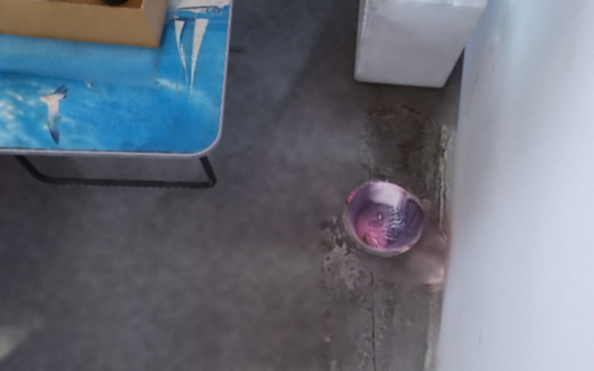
Q: The purple round container at pixel x=368, y=214 — depth?
A: 1.29 meters
Q: The spot at x=378, y=214 — depth?
A: 1.29 meters
Q: The spot at x=67, y=184 — depth?
A: 1.30 meters
Q: The spot at x=68, y=275 — depth?
A: 1.24 meters
Q: The spot at x=458, y=4 — depth?
A: 1.09 meters
Q: The spot at x=400, y=325 — depth?
A: 1.21 meters
Q: the depth at the spot at x=306, y=103?
A: 1.39 meters
Q: How far apart, point to point, are the purple round container at pixel x=368, y=214 and the spot at x=228, y=130?
A: 0.41 meters
